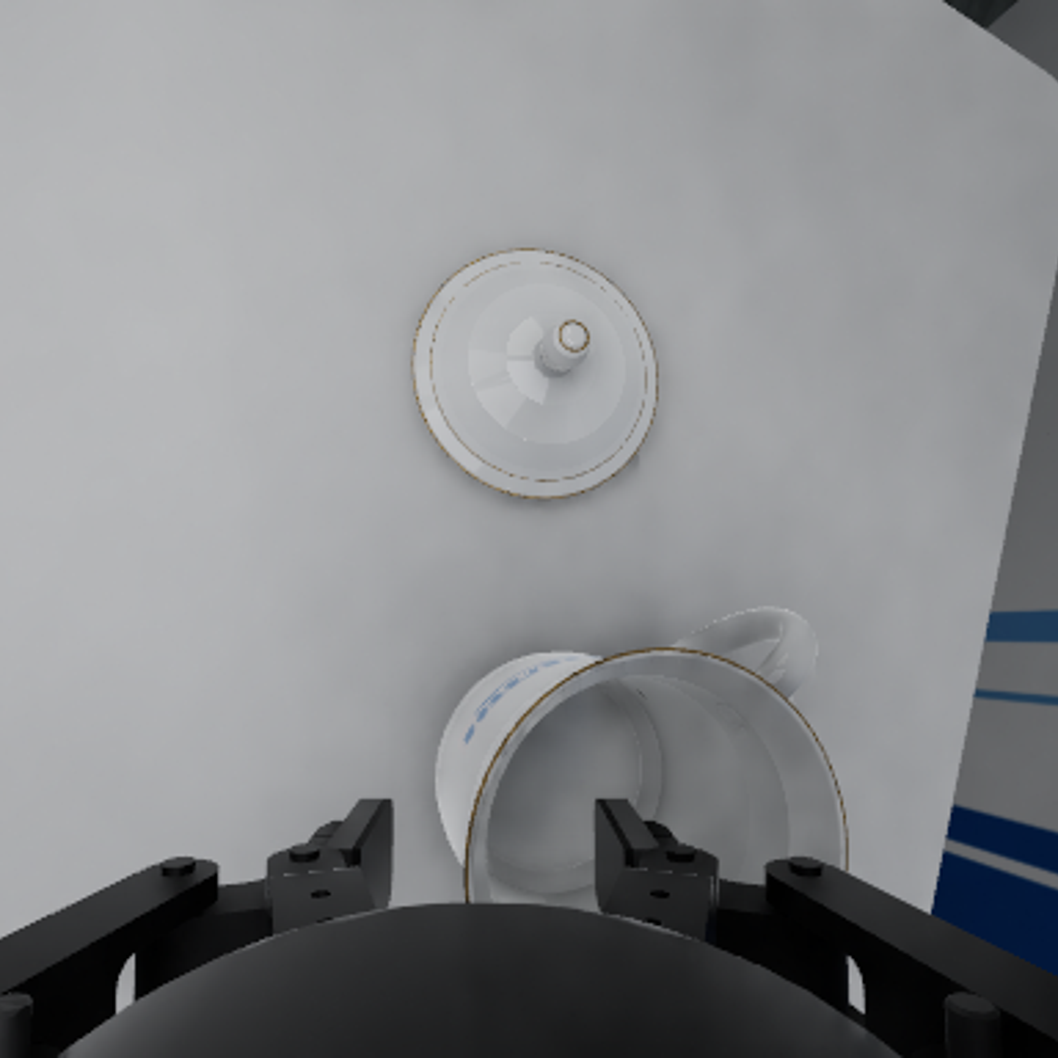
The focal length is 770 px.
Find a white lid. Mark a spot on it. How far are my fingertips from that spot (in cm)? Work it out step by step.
Where the fingertips would meet: at (493, 852), depth ≈ 16.3 cm
White lid: at (502, 356), depth ≈ 25.4 cm
Ahead = object depth − fingertip depth = 25.4 − 16.3 = 9.1 cm
Right of the fingertips ≈ 0.2 cm
Down from the fingertips ≈ -12.6 cm
Distance = √(ahead² + right² + down²) = √(9.1² + 0.2² + (-12.6)²) = 15.5 cm
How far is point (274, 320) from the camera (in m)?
0.257
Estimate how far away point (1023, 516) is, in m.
0.692
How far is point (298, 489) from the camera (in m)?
0.254
